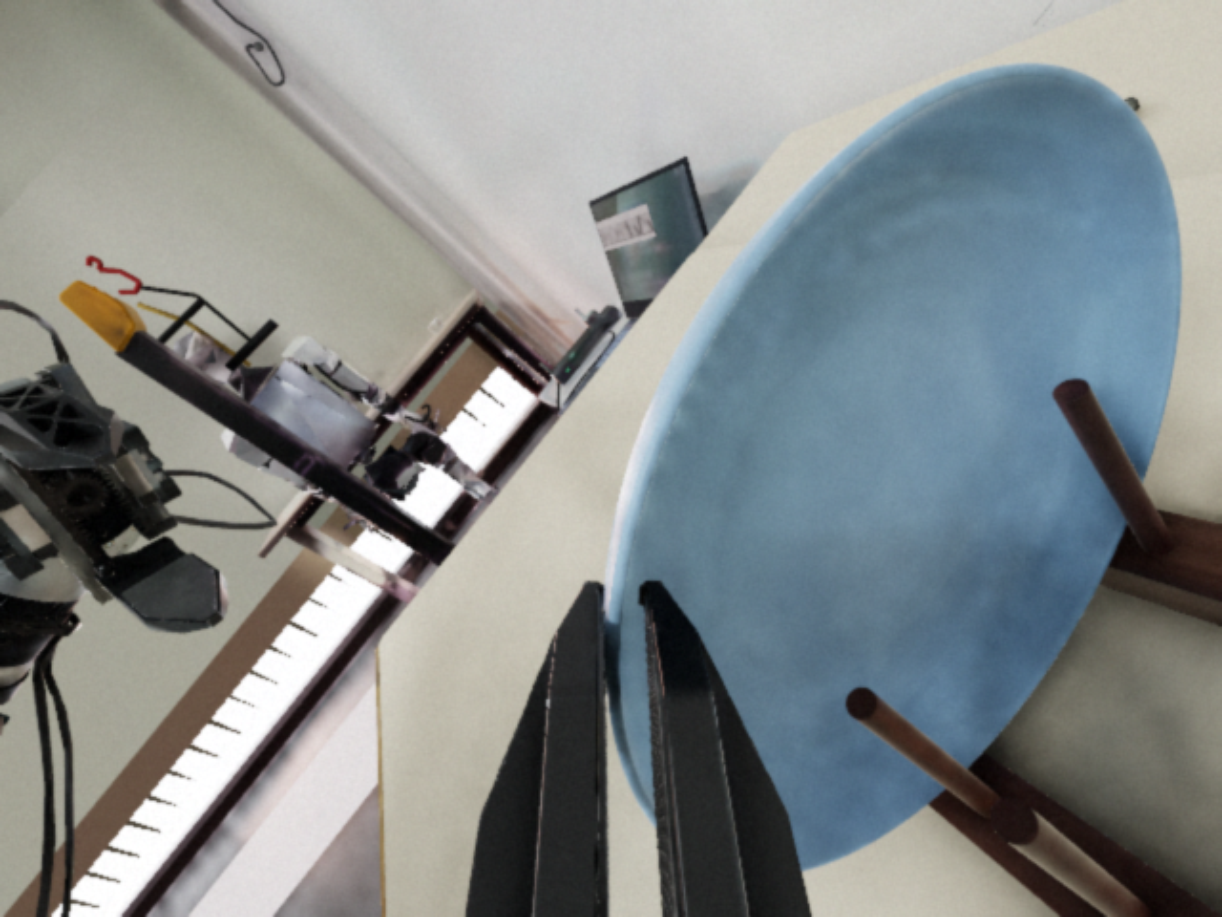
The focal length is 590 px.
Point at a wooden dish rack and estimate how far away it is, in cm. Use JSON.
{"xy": [1070, 866], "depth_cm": 11.6}
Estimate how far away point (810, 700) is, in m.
0.17
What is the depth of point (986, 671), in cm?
19.7
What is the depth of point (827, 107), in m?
0.66
